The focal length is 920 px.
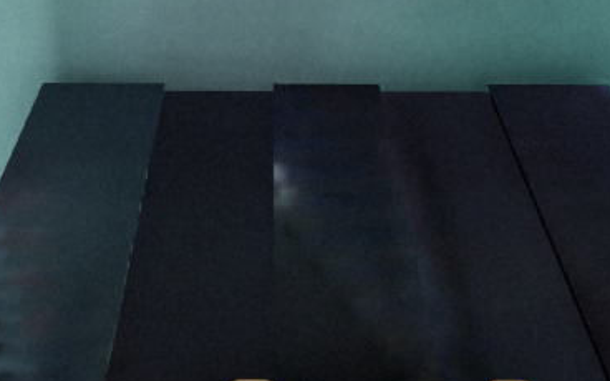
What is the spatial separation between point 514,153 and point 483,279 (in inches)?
1.35

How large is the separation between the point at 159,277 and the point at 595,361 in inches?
2.25

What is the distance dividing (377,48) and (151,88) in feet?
0.14

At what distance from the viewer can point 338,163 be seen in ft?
0.49

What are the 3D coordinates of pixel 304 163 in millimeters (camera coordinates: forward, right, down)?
(148, 0, -4)

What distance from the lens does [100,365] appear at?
10.8 cm

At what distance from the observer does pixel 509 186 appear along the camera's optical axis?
146mm

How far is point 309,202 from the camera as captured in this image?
0.14 meters

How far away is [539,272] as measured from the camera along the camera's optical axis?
0.418 ft

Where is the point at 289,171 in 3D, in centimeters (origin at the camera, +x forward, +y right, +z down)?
(14.6, -0.3, -0.3)

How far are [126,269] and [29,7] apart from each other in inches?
2.75

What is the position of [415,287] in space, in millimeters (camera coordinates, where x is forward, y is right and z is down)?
(122, 15, 13)

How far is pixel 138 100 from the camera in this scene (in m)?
0.17

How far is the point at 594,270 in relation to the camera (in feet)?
0.41

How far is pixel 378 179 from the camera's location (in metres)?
0.14

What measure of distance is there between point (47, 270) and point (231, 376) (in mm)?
32

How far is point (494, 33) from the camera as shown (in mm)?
176

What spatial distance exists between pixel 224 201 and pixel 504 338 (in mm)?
48
